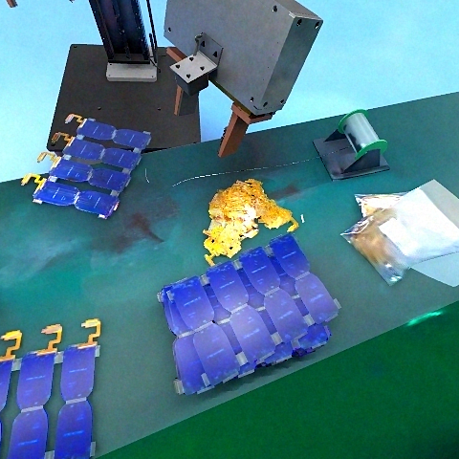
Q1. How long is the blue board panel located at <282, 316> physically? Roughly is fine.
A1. 15 cm.

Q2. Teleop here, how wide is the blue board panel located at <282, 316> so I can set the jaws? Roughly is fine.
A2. 11 cm.

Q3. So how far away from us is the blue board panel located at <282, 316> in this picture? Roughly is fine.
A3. 33 cm.

